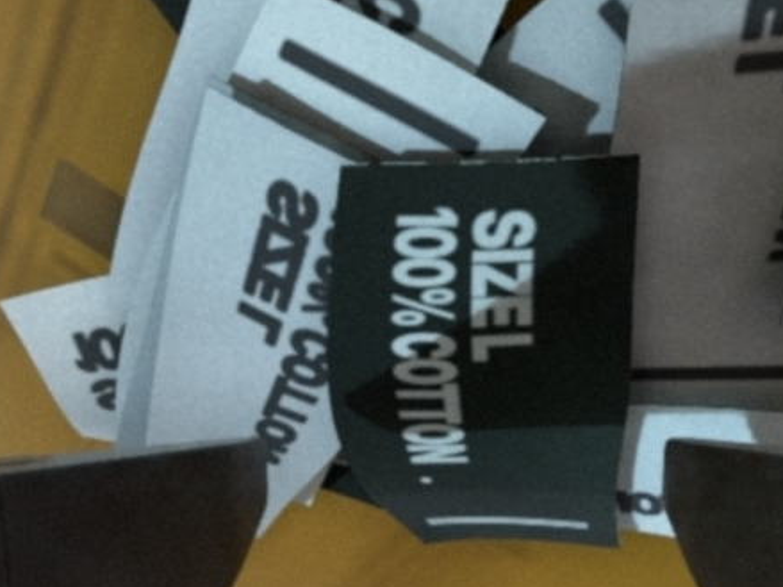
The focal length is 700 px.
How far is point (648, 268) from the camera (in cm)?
10.2
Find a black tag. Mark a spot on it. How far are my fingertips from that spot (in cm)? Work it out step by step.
Where the fingertips would meet: pixel (465, 467), depth ≈ 10.4 cm
Black tag: pixel (489, 289), depth ≈ 10.0 cm
Forward = object depth − fingertip depth = 10.0 − 10.4 = -0.4 cm
Right of the fingertips ≈ 0.4 cm
Down from the fingertips ≈ -2.6 cm
Straight-line distance = √(forward² + right² + down²) = √((-0.4)² + 0.4² + (-2.6)²) = 2.7 cm
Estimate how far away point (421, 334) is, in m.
0.105
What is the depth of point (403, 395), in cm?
11.1
